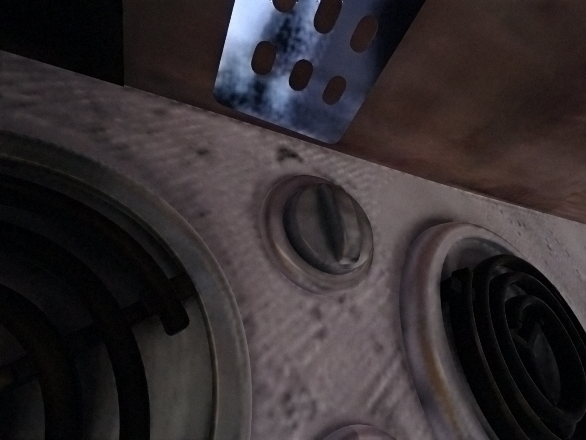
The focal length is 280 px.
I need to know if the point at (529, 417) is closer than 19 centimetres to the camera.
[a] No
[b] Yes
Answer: b
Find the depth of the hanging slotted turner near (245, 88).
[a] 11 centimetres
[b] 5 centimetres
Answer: b
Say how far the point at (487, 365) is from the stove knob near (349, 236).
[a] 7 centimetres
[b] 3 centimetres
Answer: a
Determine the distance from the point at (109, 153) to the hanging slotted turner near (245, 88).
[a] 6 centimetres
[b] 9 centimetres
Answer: a
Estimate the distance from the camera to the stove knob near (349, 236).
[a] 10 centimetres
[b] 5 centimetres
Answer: a
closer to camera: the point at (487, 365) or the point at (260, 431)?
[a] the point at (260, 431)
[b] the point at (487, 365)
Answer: a
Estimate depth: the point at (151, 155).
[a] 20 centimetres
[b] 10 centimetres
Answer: b
